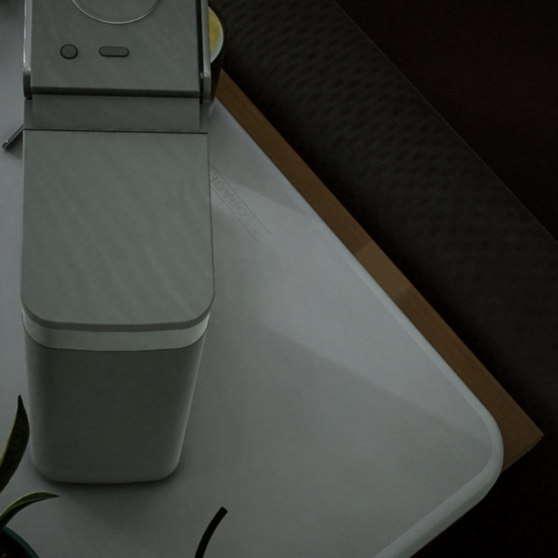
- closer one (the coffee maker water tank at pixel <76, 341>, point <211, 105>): the coffee maker water tank at pixel <76, 341>
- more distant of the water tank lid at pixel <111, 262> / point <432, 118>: point <432, 118>
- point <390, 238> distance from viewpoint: 4 ft
